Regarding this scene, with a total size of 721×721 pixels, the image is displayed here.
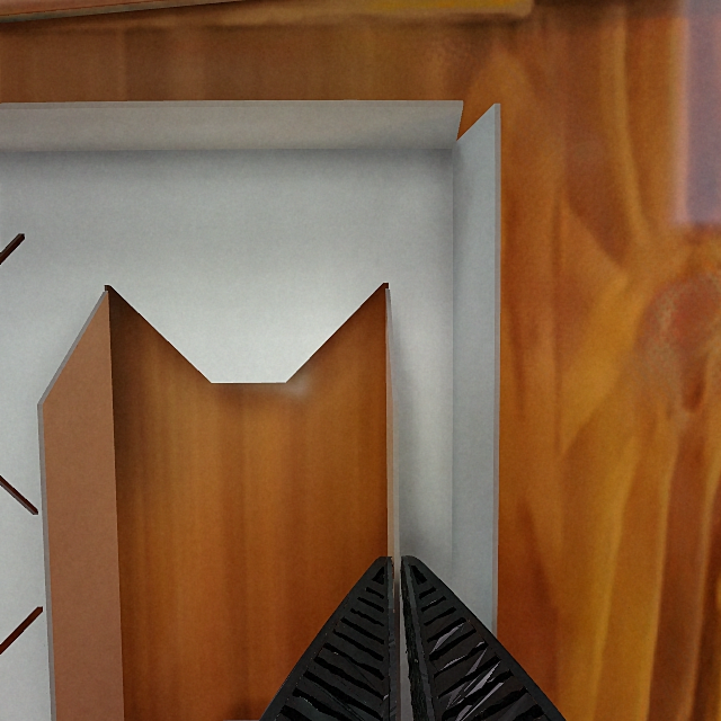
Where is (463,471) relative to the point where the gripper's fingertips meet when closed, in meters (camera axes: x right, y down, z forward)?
(0.020, -0.021, 0.010)

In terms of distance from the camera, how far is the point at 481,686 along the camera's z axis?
8.2cm

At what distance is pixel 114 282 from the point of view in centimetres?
13.2

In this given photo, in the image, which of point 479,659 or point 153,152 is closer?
point 479,659

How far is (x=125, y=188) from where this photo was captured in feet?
0.428

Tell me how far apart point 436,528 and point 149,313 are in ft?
0.361

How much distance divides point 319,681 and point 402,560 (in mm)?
34

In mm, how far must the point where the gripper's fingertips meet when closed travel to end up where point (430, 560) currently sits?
28

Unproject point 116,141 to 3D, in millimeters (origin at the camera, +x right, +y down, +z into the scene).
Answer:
(-67, -61, 121)

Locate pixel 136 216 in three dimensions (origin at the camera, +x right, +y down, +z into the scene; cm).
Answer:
(-6.7, -4.3, 13.1)

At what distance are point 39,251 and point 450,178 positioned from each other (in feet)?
0.409

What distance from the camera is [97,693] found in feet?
0.411

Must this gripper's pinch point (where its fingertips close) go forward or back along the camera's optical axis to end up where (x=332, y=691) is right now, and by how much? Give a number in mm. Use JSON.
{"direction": "back", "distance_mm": 31}

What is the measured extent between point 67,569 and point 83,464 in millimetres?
26

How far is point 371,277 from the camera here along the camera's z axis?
0.132m

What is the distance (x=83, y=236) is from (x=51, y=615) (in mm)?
103

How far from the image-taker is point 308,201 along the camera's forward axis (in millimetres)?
131

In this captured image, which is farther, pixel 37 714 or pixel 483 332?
pixel 37 714

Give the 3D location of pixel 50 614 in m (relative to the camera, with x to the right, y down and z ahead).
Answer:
(-0.076, 0.062, 0.107)

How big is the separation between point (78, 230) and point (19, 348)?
1.58 inches

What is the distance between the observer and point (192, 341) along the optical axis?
0.133 metres

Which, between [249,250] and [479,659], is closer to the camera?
[479,659]

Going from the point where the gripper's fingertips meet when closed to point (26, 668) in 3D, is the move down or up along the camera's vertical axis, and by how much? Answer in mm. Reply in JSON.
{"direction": "down", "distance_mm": 45}

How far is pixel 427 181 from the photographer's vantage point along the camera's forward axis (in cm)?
13.1

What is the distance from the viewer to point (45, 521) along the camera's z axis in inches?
4.16
